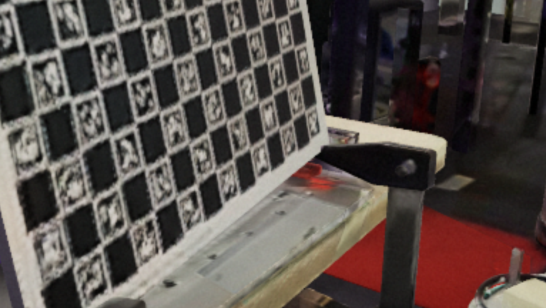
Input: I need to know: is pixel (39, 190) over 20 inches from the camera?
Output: No.
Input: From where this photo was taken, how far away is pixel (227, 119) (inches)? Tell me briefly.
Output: 18.5 inches, roughly.
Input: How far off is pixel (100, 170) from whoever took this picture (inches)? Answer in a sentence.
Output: Its depth is about 14.6 inches.
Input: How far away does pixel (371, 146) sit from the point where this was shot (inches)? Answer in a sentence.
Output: The camera is 22.2 inches from pixel (371, 146).
